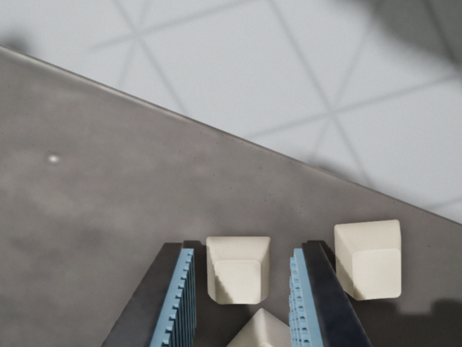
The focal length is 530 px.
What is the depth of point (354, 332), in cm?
9.4
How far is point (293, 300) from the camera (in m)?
0.124
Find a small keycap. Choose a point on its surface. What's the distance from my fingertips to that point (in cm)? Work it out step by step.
Where the fingertips would meet: at (242, 290), depth ≈ 13.5 cm
Small keycap: at (250, 260), depth ≈ 14.0 cm
Forward = object depth - fingertip depth = 14.0 - 13.5 = 0.5 cm
Right of the fingertips ≈ 0.2 cm
Down from the fingertips ≈ -0.7 cm
Total distance = √(forward² + right² + down²) = √(0.5² + 0.2² + (-0.7)²) = 0.9 cm
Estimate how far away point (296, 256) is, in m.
0.128
